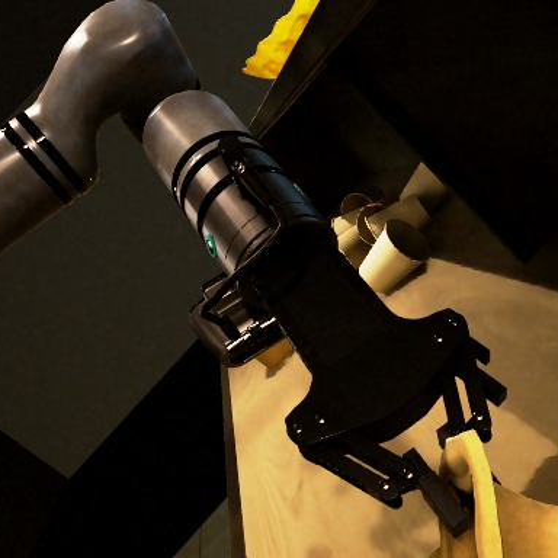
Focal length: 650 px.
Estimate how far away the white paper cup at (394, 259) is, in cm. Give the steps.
Actual span ~ 6.2 cm
Opposite edges: (378, 238), (406, 275)
Span in pixels = sqrt((406 - 378)**2 + (275 - 238)**2) = 46 px
Distance from the camera = focal length * actual span / span in pixels = 650 * 6.2 / 46 = 87.6 cm
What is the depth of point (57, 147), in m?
0.382
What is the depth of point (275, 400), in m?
0.958
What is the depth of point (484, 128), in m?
0.617
